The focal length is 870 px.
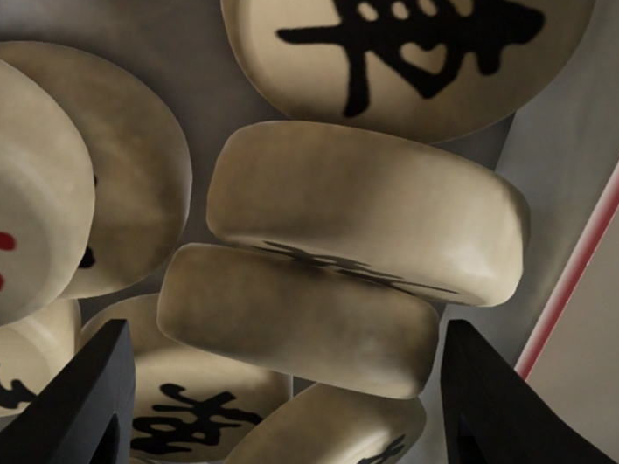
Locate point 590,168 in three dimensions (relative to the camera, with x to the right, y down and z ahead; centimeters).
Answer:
(3.4, -0.8, 10.6)

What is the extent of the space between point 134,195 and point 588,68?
0.065m

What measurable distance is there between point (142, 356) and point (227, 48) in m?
0.063

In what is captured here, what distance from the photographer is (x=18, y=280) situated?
0.377ft

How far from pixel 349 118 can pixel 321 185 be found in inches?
0.57

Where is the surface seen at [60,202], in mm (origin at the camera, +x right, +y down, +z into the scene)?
(-31, -4, 106)

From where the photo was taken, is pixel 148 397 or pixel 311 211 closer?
pixel 311 211

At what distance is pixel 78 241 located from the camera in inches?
4.42

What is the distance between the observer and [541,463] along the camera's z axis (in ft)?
0.322

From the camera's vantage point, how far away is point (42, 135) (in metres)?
0.104

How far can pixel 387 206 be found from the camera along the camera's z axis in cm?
10.4

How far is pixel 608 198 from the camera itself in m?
0.105

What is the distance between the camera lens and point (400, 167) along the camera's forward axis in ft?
0.344

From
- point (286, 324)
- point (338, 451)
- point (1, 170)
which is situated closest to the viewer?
point (1, 170)

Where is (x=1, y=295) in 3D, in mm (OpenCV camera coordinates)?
(-42, 9, 117)

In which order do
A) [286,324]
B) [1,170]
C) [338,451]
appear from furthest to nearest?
1. [338,451]
2. [286,324]
3. [1,170]

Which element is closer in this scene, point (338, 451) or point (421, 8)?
point (421, 8)

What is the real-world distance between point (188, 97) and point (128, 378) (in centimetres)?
4.5

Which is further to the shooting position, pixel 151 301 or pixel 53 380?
pixel 151 301

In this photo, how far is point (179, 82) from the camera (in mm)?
131

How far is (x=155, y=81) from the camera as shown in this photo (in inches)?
5.15
